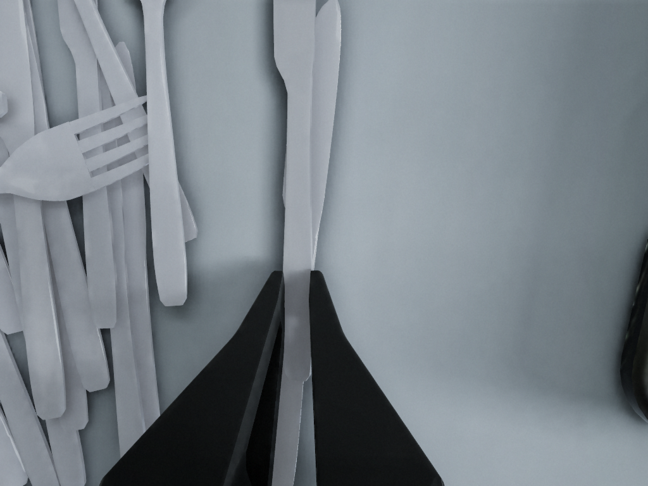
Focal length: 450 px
1. Depth reading at the white plastic fork near column 45, row 155? Answer in m. Answer in a sentence.
The depth of the white plastic fork near column 45, row 155 is 0.146 meters.
2. From where this photo was taken, how far away is pixel column 120, row 200? Answer in m. Answer in a sentence.
From the lens, pixel column 120, row 200 is about 0.151 meters away.
3. Checking: how far is pixel column 19, row 307 from my camera right now? Answer in m. Answer in a sentence.
Pixel column 19, row 307 appears at a camera distance of 0.151 meters.
4. Between pixel column 96, row 161 and pixel column 314, row 292, which is further from where the shot was taken? Answer in a sentence.
Comparing how far pixel column 314, row 292 and pixel column 96, row 161 are from the camera, the farther is pixel column 96, row 161.
